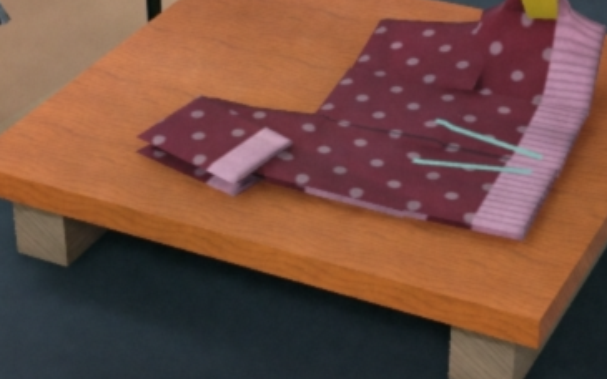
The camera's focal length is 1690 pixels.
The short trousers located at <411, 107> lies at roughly 111.6 centimetres from the camera.
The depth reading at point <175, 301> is 108.3 centimetres.
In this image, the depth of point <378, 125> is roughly 109.7 centimetres.
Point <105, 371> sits 102.1 centimetres from the camera.
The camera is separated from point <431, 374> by 101.8 centimetres.
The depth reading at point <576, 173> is 106.9 centimetres.
